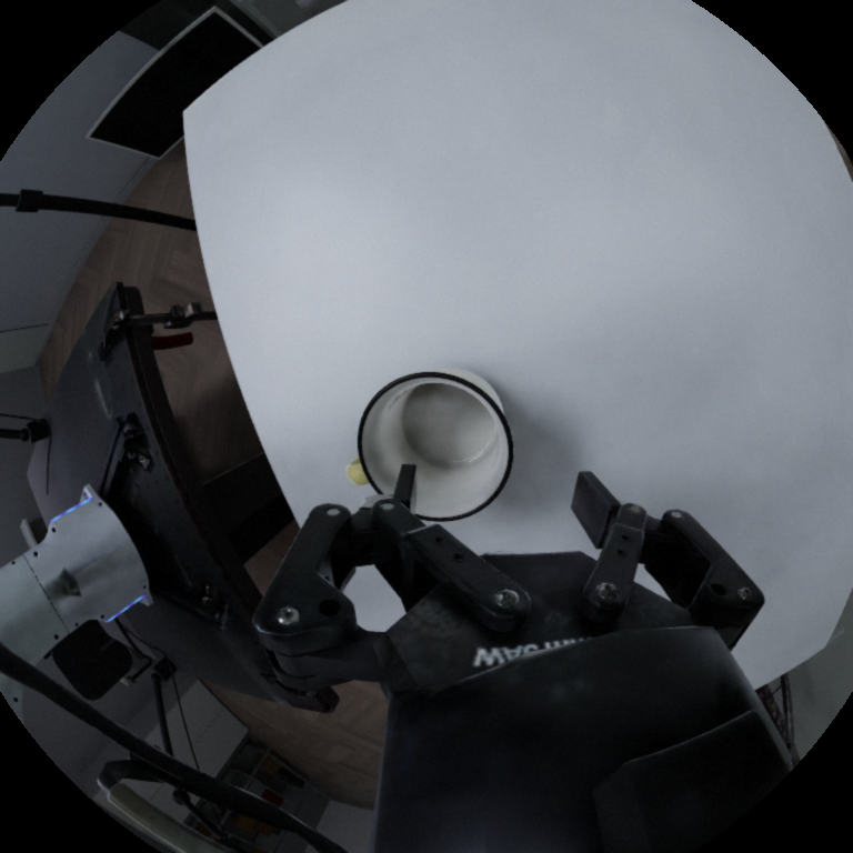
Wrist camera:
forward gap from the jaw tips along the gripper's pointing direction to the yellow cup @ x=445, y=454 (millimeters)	110
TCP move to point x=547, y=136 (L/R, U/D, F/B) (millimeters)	right: 60, then up: 246, then forward: 116
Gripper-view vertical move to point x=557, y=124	up
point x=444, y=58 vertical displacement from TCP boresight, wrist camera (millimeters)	up: 352
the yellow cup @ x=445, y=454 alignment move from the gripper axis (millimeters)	left: 24, then down: 32
